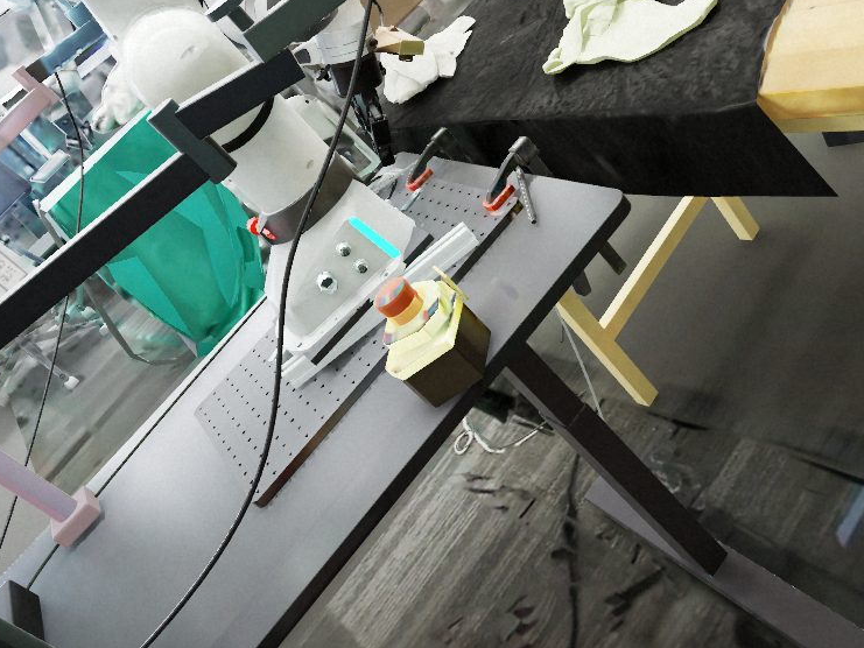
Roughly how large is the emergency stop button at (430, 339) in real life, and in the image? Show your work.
Physical size: about 13.1 cm
Endpoints: (391, 279), (464, 389)
Apparent size = sqrt((464 - 391)^2 + (389 - 279)^2) = 132 px
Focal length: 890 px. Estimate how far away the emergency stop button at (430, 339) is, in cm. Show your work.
Distance from the camera = focal length * physical size / apparent size = 890 * 13.1 / 132 = 88.3 cm
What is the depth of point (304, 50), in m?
1.299
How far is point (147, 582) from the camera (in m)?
0.994
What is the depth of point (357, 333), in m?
1.051
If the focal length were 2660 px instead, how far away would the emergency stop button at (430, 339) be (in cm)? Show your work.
Distance from the camera = focal length * physical size / apparent size = 2660 * 13.1 / 132 = 264.0 cm
